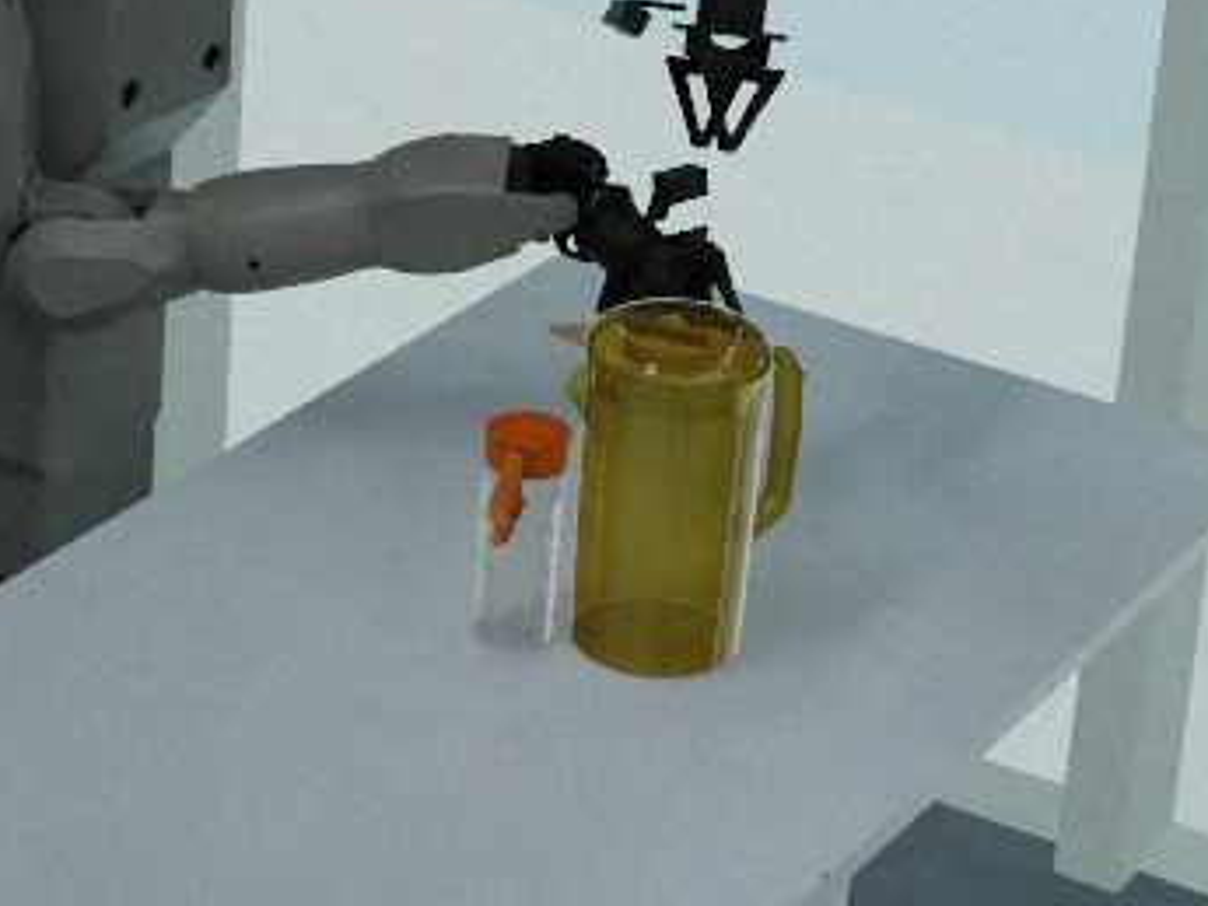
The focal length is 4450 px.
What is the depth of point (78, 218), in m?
3.802
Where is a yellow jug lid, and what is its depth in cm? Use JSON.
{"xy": [667, 334], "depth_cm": 352.5}
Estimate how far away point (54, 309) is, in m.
3.802
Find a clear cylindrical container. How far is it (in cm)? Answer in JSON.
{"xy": [512, 571], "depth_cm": 356.0}
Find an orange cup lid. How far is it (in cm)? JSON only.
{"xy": [516, 456], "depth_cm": 352.3}
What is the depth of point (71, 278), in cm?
379.0
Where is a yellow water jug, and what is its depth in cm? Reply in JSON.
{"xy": [646, 515], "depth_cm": 351.3}
